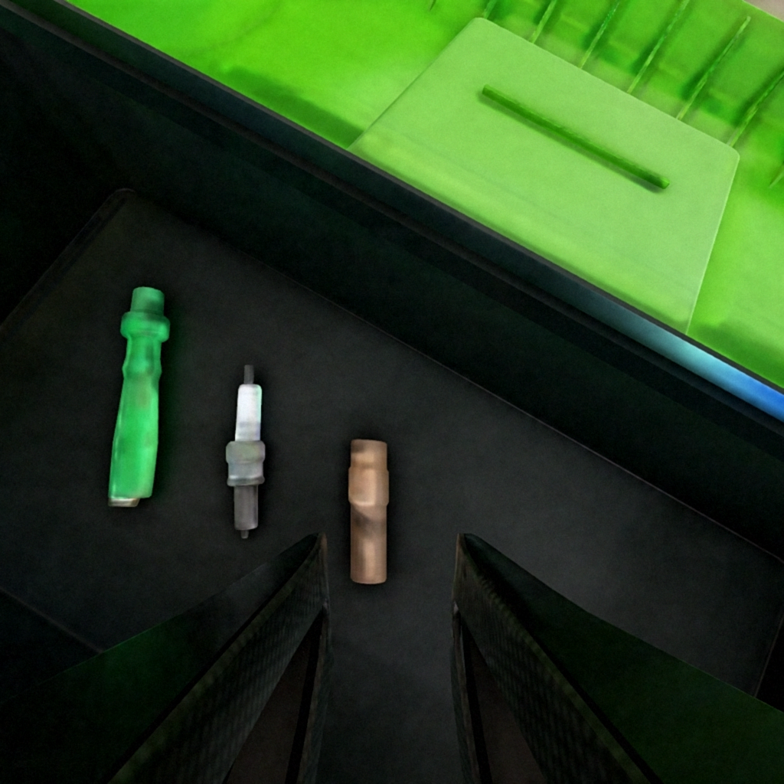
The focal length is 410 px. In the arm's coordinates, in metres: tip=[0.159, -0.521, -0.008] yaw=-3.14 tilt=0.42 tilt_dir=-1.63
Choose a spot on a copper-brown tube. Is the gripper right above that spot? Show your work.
Copper-brown tube: at (364, 454)
Spot straight below the gripper: (383, 508)
Gap right in the picture ~ -0.007 m
Gap up in the picture ~ 0.022 m
Picture right, in the arm's axes = (cos(yaw), sin(yaw)) = (cos(-3.14), sin(-3.14)) = (-1.000, -0.002)
Picture up, in the arm's axes = (-sin(yaw), cos(yaw)) = (0.002, -1.000)
Move = gap right * picture right + gap up * picture up = -0.007 * (-1.000, -0.002) + 0.022 * (0.002, -1.000) = (0.007, -0.022) m
Target = tip + move = (0.159, -0.521) + (0.007, -0.022) = (0.166, -0.543) m
Distance to move = sqrt(0.007**2 + (-0.022)**2) = 0.023 m
Lined up (within 0.02 m)? 0.023 >= 0.02, so no
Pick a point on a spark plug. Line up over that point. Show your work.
Spark plug: at (246, 510)
Spot straight below the gripper: (383, 508)
Gap right in the picture ~ -0.056 m
Gap up in the picture ~ -0.001 m
Picture right, in the arm's axes = (cos(yaw), sin(yaw)) = (cos(-3.14), sin(-3.14)) = (-1.000, -0.002)
Picture up, in the arm's axes = (-sin(yaw), cos(yaw)) = (0.002, -1.000)
Move = gap right * picture right + gap up * picture up = -0.056 * (-1.000, -0.002) + (-0.001) * (0.002, -1.000) = (0.056, 0.001) m
Target = tip + move = (0.159, -0.521) + (0.056, 0.001) = (0.215, -0.520) m
Distance to move = sqrt(0.056**2 + 0.001**2) = 0.056 m
Lined up already (within 0.02 m)? 0.056 >= 0.02, so no
